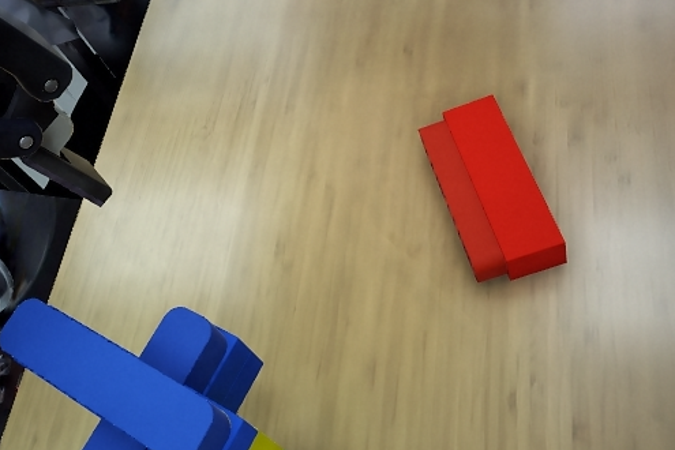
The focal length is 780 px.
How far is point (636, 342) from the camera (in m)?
0.47
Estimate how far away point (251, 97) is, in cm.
68.9
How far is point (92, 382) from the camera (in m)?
0.34
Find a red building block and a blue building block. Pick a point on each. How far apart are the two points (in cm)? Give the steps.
Red building block: at (502, 191), depth: about 52.4 cm
Blue building block: at (195, 430), depth: about 31.6 cm
Difference in the image plane: about 20.5 cm
Depth difference = 52.4 - 31.6 = 20.8 cm
Straight-line distance = sqrt(difference in the image plane^2 + depth difference^2) = sqrt(20.5^2 + 20.8^2) = 29.2 cm
